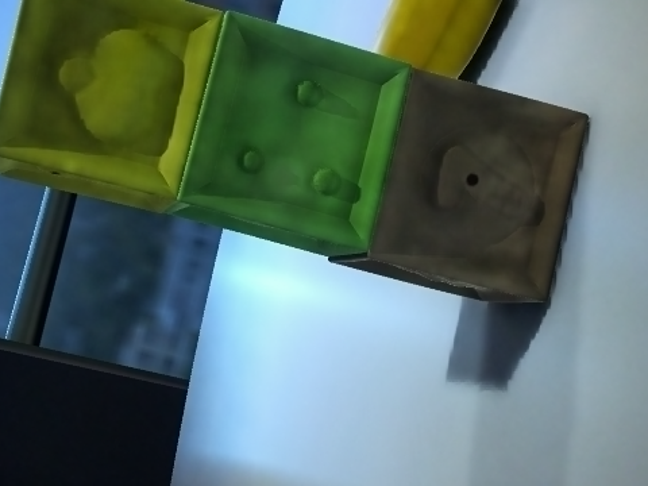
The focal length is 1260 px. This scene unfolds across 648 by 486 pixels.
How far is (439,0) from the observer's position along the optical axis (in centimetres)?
45.6

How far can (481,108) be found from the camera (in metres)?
0.355

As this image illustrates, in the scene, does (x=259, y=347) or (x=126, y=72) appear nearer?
(x=126, y=72)

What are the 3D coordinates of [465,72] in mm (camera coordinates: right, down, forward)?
(56, -67, 499)

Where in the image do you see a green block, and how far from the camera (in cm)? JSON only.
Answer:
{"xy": [319, 142], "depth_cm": 34.6}

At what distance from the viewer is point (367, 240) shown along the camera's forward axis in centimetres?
34.3

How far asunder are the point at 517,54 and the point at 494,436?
141 millimetres

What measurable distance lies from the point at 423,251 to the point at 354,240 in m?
0.020

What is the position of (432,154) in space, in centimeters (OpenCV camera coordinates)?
(3.0, -2.5, 35.2)

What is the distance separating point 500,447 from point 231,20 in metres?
0.143

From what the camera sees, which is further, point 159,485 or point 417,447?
point 159,485

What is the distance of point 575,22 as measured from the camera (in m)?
0.391

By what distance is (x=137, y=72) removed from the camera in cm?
33.5

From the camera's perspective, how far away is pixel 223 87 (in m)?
0.339

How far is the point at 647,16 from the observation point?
33.8cm

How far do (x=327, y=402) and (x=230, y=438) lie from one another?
263mm

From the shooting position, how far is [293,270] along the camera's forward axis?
0.761 meters

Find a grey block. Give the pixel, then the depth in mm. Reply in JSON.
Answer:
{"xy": [485, 161], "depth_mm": 354}

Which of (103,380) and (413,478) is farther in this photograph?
(103,380)

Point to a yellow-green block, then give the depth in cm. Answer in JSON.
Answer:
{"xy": [74, 119], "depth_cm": 33.4}
